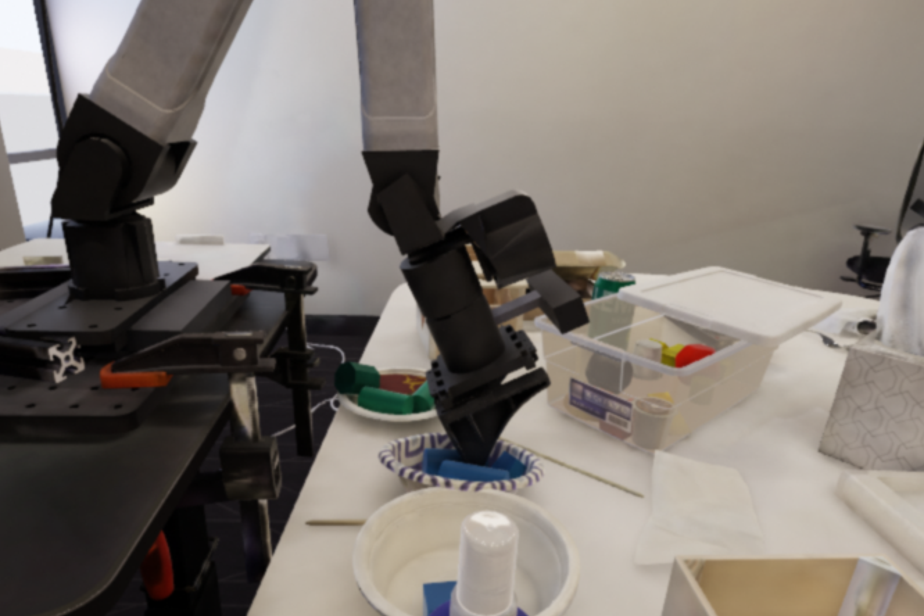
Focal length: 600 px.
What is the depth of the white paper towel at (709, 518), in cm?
52.4
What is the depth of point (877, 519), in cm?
55.0
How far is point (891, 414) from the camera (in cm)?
62.2
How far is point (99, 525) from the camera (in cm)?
29.4
